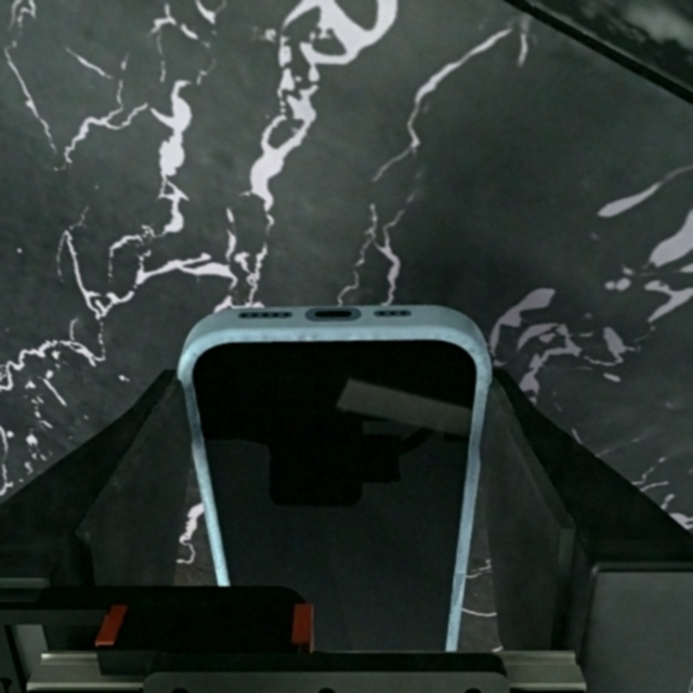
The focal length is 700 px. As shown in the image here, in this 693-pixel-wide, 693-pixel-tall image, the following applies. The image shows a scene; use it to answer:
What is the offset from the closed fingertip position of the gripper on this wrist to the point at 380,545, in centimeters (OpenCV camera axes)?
(1.3, 4.0, 1.8)

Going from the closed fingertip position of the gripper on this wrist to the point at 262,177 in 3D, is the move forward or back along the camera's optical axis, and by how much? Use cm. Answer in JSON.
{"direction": "forward", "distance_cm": 5.6}

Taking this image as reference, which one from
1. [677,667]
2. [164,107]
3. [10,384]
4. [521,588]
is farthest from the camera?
[10,384]

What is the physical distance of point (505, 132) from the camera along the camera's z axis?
21.7cm

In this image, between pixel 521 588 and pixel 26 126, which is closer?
pixel 521 588

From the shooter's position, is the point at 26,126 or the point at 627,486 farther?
the point at 26,126

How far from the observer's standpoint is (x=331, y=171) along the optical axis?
23.7cm

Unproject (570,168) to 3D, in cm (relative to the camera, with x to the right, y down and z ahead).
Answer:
(7.0, -5.6, 22.0)

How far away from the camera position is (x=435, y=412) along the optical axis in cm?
17.6

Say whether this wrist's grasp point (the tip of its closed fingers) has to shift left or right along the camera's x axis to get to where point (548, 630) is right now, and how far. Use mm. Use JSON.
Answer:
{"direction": "right", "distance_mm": 39}

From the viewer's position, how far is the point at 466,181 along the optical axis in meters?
0.229

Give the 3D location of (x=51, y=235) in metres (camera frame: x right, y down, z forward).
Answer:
(-0.117, -0.044, 0.278)

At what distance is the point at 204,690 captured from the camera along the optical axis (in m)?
0.096

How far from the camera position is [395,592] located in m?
0.218

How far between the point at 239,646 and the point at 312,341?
7.8cm

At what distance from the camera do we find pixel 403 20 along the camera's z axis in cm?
20.3

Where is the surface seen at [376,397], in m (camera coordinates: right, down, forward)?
(0.007, 0.013, 0.173)

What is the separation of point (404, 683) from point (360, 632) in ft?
0.473

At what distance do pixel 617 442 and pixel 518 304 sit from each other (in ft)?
0.257

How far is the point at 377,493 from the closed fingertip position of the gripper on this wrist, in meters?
0.025

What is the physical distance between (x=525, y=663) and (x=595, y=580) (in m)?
0.018

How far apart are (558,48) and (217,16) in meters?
0.101

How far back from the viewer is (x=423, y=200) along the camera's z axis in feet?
0.776

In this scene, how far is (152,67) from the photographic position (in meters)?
0.227

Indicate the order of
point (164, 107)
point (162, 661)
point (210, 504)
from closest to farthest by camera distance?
point (162, 661) < point (210, 504) < point (164, 107)

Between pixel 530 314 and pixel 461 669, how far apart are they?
0.178m

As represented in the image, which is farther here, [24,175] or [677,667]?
[24,175]
